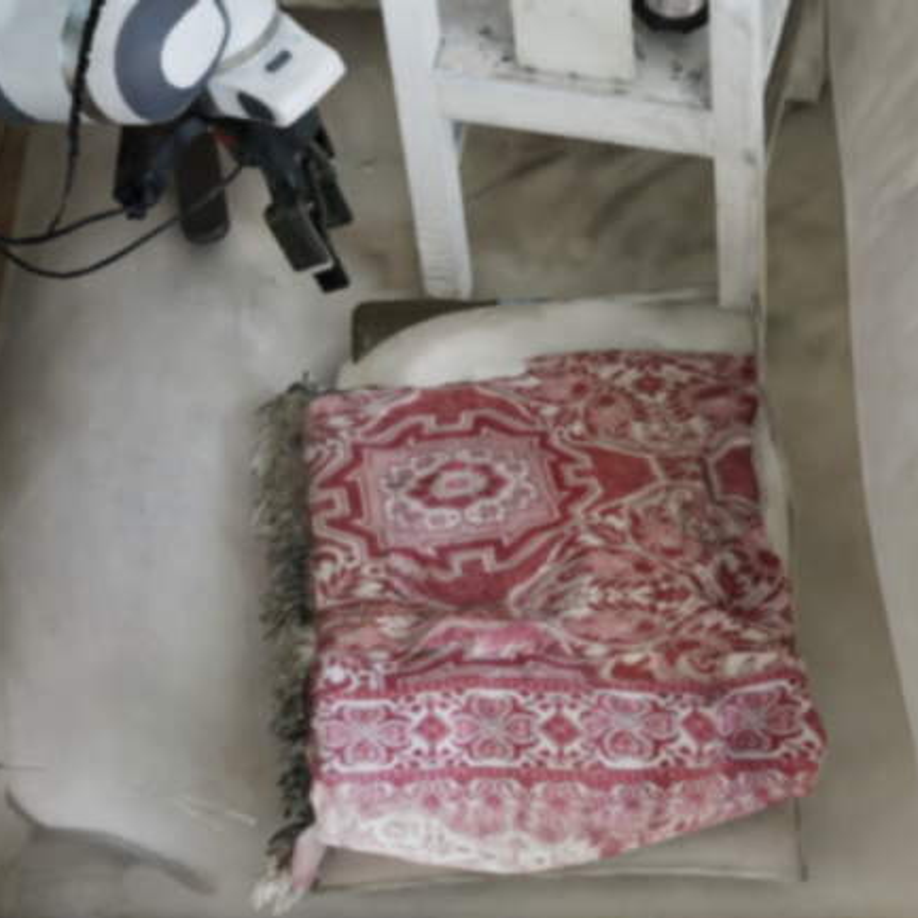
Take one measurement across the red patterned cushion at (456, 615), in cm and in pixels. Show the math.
True span ≈ 35.7 cm
Edge pixels: (278, 645), (780, 561)
Span in pixels = √((780 − 278)² + (645 − 561)²) = 509 px
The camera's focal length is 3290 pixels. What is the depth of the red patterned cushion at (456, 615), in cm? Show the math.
Depth = focal length × true span ÷ span in pixels = 3290 × 35.7 ÷ 509 = 230.8 cm
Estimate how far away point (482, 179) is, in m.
2.625
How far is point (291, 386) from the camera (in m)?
2.419
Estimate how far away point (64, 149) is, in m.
2.621
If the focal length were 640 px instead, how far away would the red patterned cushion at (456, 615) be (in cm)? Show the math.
Depth = focal length × true span ÷ span in pixels = 640 × 35.7 ÷ 509 = 44.9 cm
